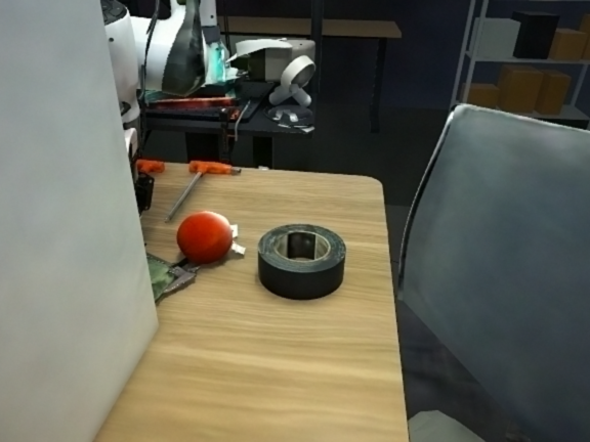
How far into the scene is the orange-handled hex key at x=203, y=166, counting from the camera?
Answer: 95.1 centimeters
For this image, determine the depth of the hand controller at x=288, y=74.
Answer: 102.2 centimeters
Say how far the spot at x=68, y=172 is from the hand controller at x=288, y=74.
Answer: 75.9 centimeters
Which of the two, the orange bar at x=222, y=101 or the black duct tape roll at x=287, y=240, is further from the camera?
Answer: the orange bar
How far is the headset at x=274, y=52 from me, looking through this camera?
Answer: 103.2 centimeters
